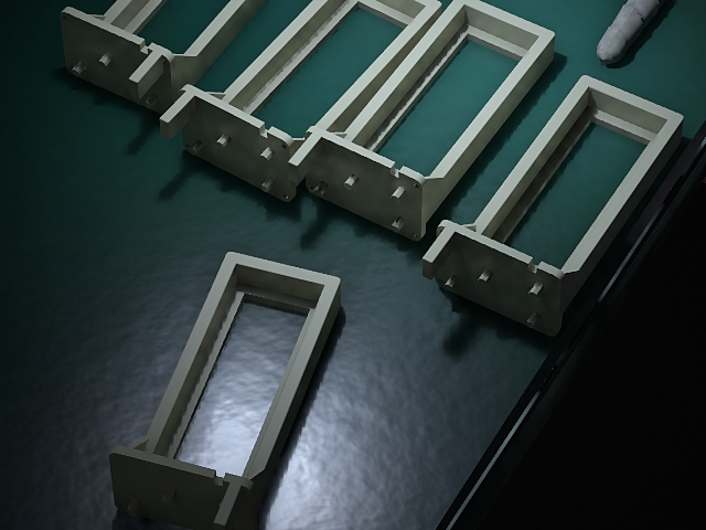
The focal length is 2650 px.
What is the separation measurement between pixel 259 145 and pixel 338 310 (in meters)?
0.084

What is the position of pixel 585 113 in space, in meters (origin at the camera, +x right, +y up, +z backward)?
(0.107, 0.070, -1.217)

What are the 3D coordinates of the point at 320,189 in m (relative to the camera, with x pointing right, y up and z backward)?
(-0.014, 0.034, -1.177)

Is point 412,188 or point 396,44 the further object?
point 396,44

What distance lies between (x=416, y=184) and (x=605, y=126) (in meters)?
0.116

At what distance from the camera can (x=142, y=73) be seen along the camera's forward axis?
1.182 m

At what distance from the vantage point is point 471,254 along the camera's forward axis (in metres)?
1.129

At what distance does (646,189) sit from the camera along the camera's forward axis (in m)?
1.190

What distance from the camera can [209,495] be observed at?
105.3 centimetres

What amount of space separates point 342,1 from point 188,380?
0.783ft

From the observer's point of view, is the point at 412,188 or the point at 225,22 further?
the point at 225,22

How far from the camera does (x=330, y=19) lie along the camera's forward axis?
1.255 meters

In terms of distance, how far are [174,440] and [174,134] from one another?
150 mm

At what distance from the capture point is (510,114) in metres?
1.221

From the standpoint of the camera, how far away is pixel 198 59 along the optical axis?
1.226 metres

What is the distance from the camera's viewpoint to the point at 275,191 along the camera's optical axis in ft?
3.896

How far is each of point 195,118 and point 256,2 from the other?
0.318 feet

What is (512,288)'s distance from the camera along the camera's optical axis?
113.0 centimetres

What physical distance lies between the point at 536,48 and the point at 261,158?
14.9 centimetres

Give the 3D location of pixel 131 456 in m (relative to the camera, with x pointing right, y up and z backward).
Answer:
(-0.088, -0.076, -1.049)

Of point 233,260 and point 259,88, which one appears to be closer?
point 233,260
